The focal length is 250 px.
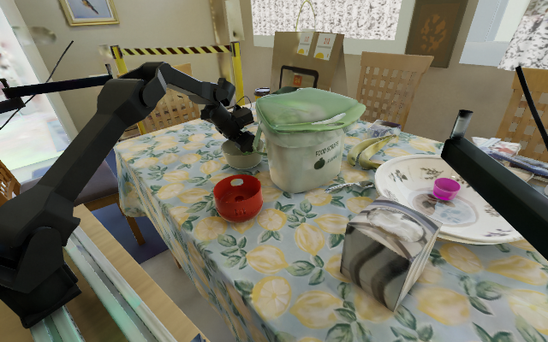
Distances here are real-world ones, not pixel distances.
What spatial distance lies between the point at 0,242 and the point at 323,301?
1.505 feet

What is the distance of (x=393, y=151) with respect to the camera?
0.899m

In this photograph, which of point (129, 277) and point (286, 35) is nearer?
point (129, 277)

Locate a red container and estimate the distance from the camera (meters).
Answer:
(235, 197), 0.692 meters

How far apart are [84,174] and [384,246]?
1.512 ft

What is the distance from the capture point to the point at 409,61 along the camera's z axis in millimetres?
1448

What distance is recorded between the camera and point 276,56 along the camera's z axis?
1.043 meters

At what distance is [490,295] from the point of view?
44.6 centimetres

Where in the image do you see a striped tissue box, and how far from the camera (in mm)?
[390,271], 395 mm

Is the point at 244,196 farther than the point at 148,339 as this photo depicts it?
Yes

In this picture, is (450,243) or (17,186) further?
(17,186)

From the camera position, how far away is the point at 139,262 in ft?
4.764

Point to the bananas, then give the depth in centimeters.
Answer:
(372, 144), 85.4 centimeters

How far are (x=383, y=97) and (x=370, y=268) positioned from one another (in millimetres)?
1426

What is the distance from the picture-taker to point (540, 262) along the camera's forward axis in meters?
0.496

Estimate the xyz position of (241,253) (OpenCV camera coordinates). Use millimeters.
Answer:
(-71, 179, 549)

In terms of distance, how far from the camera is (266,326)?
1.394 feet

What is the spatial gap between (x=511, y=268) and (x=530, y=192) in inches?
16.90

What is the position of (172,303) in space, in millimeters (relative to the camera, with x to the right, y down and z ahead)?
(-158, 207, 396)

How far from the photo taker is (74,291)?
363 millimetres

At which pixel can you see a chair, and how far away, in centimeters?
[387,61], 154.2 centimeters
